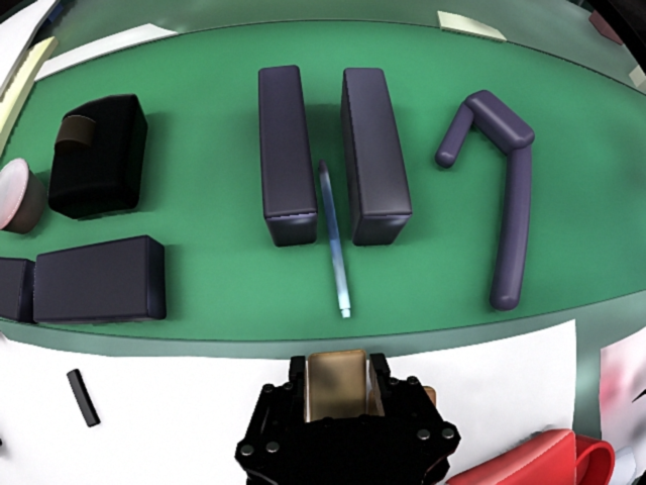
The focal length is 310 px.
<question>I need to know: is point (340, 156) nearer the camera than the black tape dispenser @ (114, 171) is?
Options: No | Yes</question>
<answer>No</answer>
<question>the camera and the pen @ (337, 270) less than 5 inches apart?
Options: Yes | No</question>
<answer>No</answer>
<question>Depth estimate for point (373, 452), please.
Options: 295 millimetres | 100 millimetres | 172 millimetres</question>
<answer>100 millimetres</answer>
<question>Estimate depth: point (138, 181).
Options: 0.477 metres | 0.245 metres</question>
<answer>0.245 metres</answer>
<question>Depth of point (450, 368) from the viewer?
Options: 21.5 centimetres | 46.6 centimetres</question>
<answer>21.5 centimetres</answer>
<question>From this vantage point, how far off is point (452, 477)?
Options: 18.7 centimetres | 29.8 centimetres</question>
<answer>18.7 centimetres</answer>
